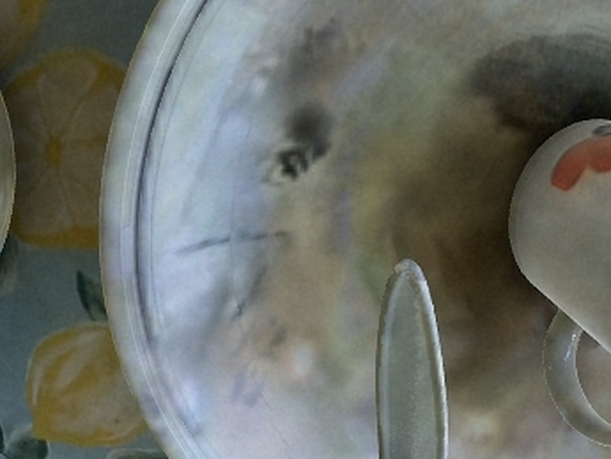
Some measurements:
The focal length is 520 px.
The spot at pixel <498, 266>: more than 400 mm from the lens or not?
nope
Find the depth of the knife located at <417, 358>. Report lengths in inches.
3.7
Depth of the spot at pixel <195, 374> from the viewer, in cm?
16.0
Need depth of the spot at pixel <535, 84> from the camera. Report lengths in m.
0.184
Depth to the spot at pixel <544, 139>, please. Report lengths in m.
0.191
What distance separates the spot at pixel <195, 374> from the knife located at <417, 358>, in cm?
9.0
